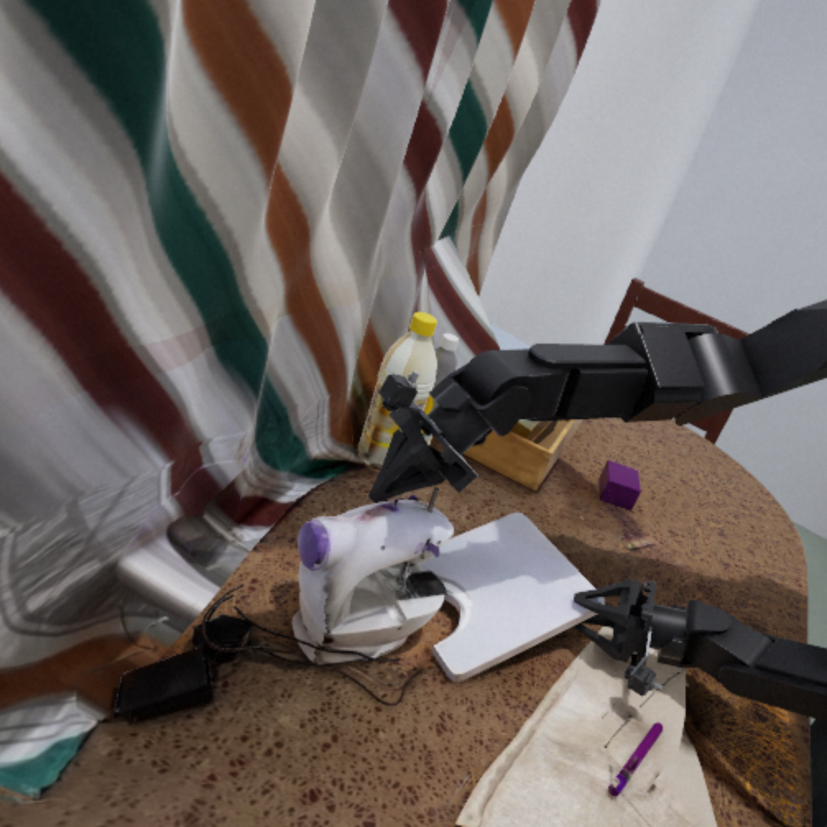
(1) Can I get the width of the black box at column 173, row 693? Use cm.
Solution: About 5.2 centimetres
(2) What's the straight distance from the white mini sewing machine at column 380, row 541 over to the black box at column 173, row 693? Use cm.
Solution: About 24.4 centimetres
